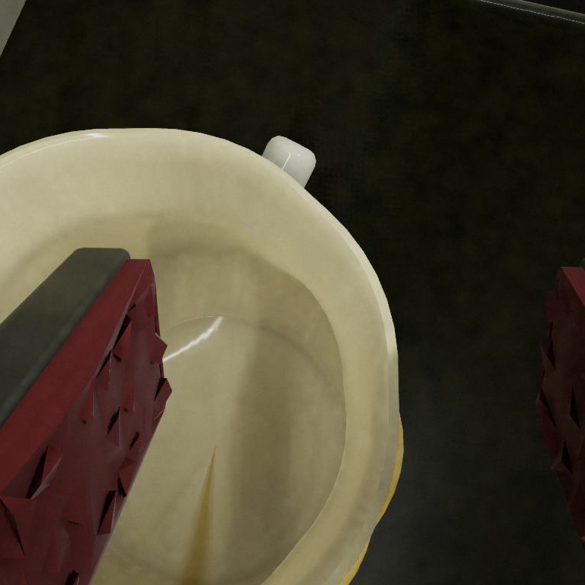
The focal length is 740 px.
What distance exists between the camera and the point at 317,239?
0.08 meters

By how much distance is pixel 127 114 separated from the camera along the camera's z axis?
16.8 centimetres

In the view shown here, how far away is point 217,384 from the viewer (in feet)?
0.47

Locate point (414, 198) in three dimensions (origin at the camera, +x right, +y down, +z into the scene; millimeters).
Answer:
(26, -20, 156)

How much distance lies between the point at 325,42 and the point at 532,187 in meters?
0.06

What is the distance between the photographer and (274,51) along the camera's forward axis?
0.556ft

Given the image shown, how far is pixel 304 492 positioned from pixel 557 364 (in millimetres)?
78

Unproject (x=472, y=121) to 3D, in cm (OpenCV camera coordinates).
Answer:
(3.9, -3.7, 16.0)

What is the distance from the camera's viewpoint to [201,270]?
0.14 m

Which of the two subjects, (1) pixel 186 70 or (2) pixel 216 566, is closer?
(2) pixel 216 566

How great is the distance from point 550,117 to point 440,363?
2.37 inches

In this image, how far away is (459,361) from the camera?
145 mm

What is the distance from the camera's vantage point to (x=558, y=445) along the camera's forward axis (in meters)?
0.07

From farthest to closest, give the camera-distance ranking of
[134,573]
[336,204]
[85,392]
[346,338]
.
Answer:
[336,204] → [134,573] → [346,338] → [85,392]

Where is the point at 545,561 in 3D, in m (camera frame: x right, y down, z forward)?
(0.047, 0.049, 0.133)

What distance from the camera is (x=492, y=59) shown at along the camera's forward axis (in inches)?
6.48

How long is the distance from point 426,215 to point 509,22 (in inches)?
2.02

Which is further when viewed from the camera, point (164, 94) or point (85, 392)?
point (164, 94)

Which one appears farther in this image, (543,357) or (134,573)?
(134,573)

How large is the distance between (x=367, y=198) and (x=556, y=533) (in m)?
0.08

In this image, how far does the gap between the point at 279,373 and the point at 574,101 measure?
8.8 cm

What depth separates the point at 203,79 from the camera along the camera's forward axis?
16.9cm

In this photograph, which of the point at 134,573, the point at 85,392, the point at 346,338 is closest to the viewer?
the point at 85,392
